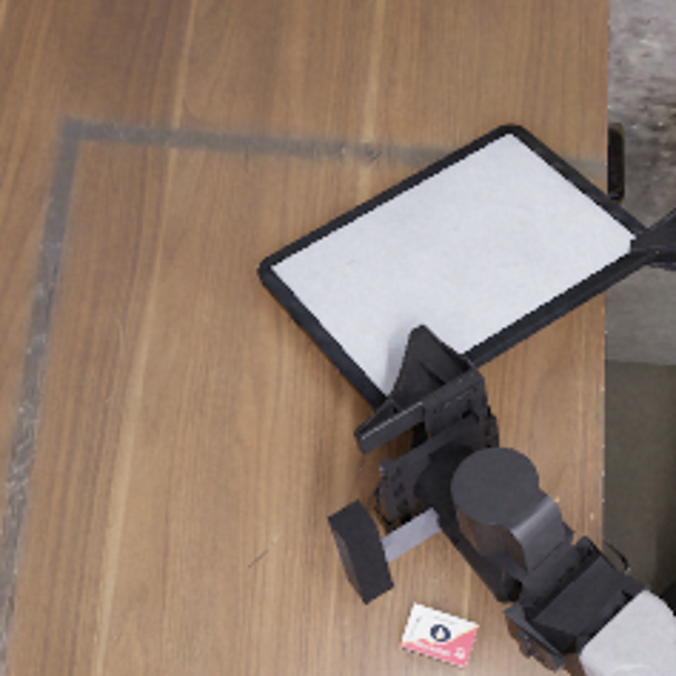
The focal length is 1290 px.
Would you say the whiteboard at (497, 195) lies more than 230 cm from where the camera is?
no
How far is the surface at (554, 241) from where the picture was taken?
107.8 cm
depth of the surface at (161, 249)
114.7 cm
By what amount is the surface at (631, 149) deeper than the surface at (181, 340)?
42.0 cm
Estimate depth: the surface at (363, 141).
119.2 cm
